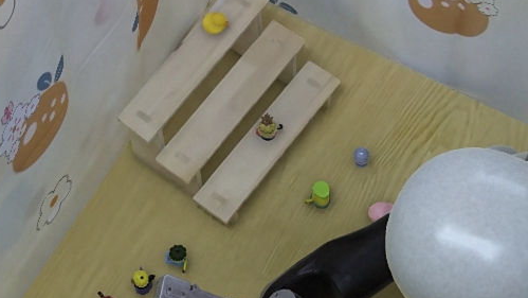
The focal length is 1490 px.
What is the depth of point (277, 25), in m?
2.316
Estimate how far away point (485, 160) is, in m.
1.475
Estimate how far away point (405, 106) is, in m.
2.358
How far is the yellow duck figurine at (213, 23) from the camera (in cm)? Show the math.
Physical span ≈ 4.1 cm
Edge pixels: (202, 23), (228, 23)
Span in the image = 228 - 202 = 26 px
Depth = focal length · physical span / span in the image = 1490 · 4.1 / 26 = 235.0 cm
